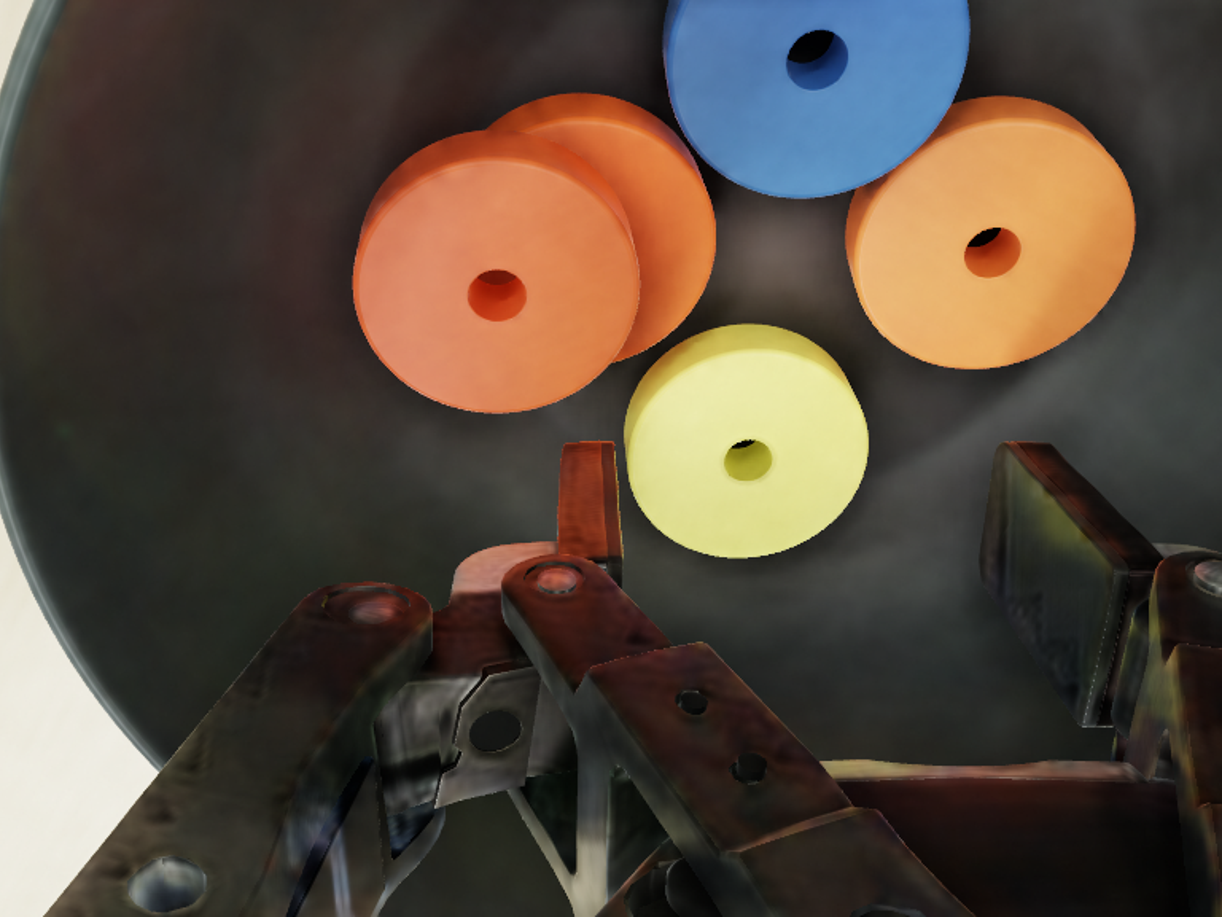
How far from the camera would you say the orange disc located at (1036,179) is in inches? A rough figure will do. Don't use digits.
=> six inches
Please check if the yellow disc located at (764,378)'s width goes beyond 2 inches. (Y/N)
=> N
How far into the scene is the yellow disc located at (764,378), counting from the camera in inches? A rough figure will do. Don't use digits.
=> seven inches
